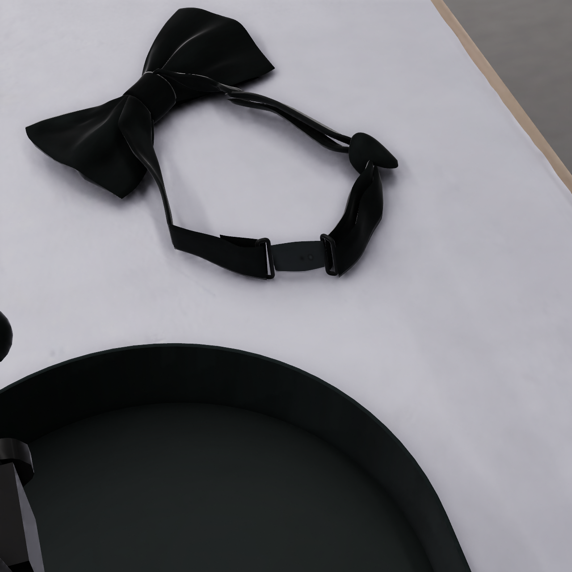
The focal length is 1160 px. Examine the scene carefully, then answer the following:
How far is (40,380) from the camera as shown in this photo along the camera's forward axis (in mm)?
332

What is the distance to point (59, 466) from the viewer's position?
34.3 centimetres

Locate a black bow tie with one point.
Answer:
(218,61)

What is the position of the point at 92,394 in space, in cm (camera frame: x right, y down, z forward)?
(-5.8, 3.2, 34.6)

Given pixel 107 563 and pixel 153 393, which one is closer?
pixel 107 563

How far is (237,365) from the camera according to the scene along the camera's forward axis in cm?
33.8

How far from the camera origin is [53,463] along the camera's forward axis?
1.128ft

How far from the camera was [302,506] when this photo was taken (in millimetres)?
333

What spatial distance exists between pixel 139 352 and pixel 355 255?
0.088 m

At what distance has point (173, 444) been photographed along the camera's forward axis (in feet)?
1.139

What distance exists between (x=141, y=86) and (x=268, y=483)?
0.550ft

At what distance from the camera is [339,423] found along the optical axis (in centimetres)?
33.4

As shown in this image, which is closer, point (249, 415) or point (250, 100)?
point (249, 415)

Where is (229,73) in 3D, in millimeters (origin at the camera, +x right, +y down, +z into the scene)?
(-22, -82, 447)

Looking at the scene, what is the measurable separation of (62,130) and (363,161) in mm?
111

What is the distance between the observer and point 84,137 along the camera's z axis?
0.415 metres

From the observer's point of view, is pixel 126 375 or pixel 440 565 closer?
pixel 440 565
